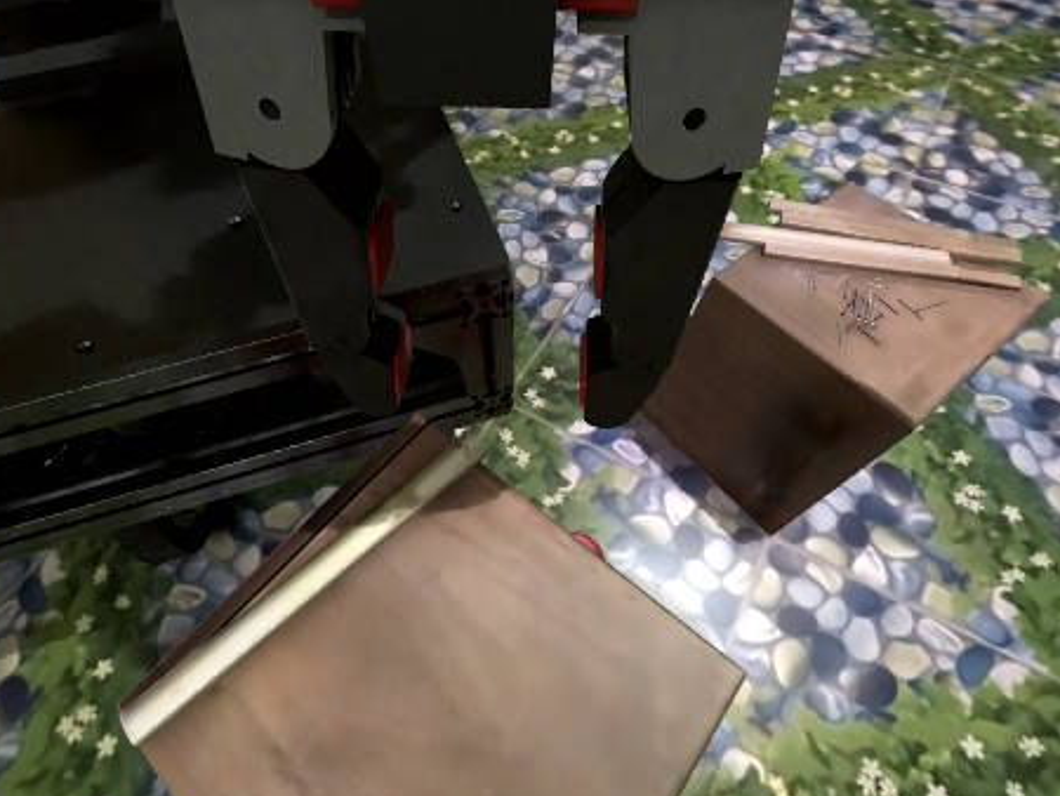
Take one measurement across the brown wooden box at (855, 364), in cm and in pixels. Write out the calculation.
Physical span ≈ 23.3 cm
Edge pixels: (748, 252), (916, 428)
Apparent span = √((916 − 748)² + (428 − 252)²) = 243 px
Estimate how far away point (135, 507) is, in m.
0.418
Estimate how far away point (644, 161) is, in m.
0.148
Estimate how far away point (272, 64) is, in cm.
13.4
